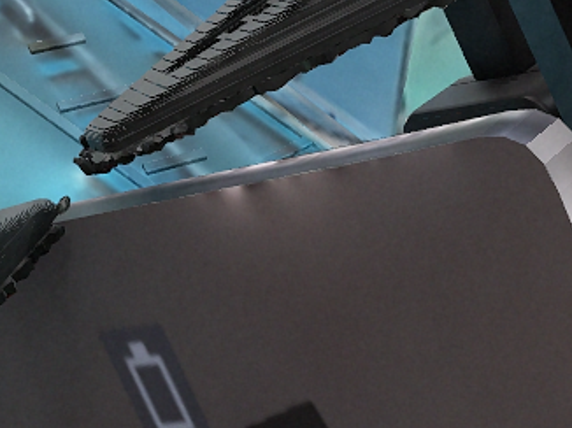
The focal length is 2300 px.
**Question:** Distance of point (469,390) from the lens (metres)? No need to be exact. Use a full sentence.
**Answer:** Seen from the camera, point (469,390) lies at a depth of 0.30 m.

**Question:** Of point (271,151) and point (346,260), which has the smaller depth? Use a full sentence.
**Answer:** Between point (271,151) and point (346,260), the one more in the foreground is point (346,260).

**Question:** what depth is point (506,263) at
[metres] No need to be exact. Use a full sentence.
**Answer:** From the lens, point (506,263) is about 0.28 m away.

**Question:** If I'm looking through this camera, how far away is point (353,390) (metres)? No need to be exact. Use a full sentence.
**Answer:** Point (353,390) has a depth from the camera of 0.31 m.

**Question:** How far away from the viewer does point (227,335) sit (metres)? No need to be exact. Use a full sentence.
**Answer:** Point (227,335) is at a depth of 0.32 m.

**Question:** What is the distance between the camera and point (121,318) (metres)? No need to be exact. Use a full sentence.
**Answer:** The picture puts point (121,318) at a depth of 0.34 m.

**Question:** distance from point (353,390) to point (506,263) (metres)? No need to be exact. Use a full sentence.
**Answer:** The vector from point (353,390) to point (506,263) has a length of 0.04 m.

